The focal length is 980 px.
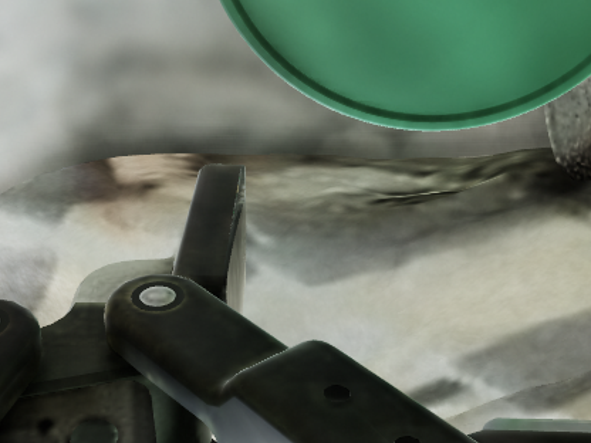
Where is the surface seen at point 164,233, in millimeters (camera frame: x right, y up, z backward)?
(-33, -3, -246)

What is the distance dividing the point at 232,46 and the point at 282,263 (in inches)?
2.47

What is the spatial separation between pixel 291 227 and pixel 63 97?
0.079 m

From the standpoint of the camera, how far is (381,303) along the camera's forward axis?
0.239m

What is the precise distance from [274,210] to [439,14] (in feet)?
0.270

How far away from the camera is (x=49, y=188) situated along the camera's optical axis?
0.869 feet

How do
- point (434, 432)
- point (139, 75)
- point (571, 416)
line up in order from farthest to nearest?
point (139, 75) > point (571, 416) > point (434, 432)

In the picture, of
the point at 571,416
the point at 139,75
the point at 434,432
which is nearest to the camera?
the point at 434,432

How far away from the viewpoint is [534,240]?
0.785 ft

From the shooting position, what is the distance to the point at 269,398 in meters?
0.088

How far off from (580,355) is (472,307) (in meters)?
0.027

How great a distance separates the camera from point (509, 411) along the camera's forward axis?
23.0cm

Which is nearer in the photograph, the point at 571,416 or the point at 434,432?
the point at 434,432

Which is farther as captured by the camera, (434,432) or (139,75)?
(139,75)

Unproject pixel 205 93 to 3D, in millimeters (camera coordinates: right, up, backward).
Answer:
(-25, 36, -271)

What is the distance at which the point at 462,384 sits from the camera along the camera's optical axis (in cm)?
22.7

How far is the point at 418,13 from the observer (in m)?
0.184

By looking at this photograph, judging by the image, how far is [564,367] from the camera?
0.223 meters

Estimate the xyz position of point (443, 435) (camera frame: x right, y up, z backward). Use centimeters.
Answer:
(1.3, -1.8, -8.4)

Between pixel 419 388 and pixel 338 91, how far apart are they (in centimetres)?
7.7

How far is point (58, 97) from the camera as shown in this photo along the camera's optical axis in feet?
0.899
